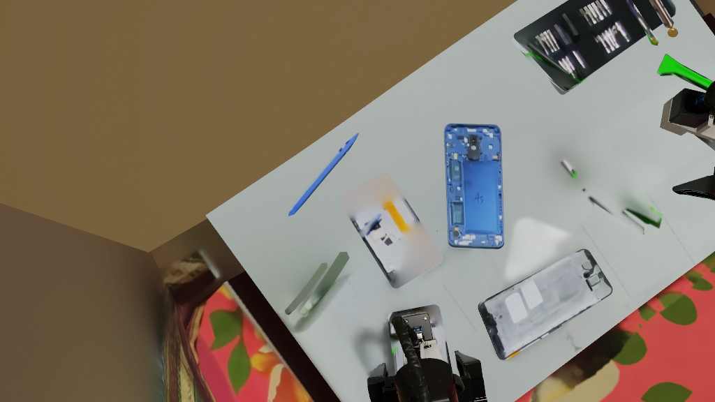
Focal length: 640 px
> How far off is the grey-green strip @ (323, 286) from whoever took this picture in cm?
85.7cm
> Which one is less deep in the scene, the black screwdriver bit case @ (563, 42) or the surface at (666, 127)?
the surface at (666, 127)
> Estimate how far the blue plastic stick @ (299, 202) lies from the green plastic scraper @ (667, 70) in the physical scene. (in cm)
54.5cm
